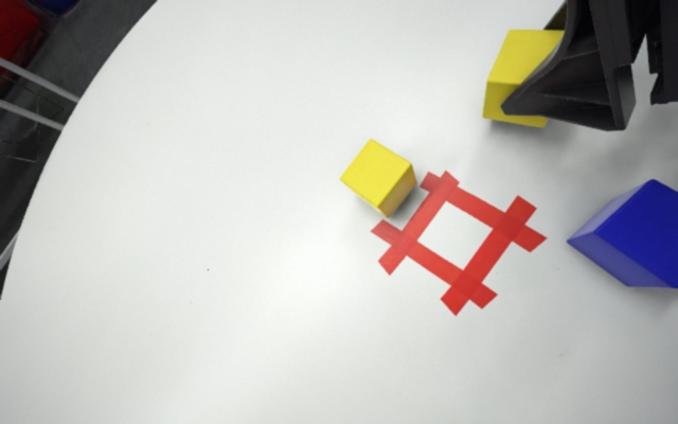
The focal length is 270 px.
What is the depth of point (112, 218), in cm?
45.4
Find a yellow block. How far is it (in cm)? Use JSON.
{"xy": [384, 189], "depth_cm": 23.7}
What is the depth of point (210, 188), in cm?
38.7
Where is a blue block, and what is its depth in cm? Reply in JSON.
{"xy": [640, 254], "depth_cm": 16.7}
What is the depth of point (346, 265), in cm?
28.6
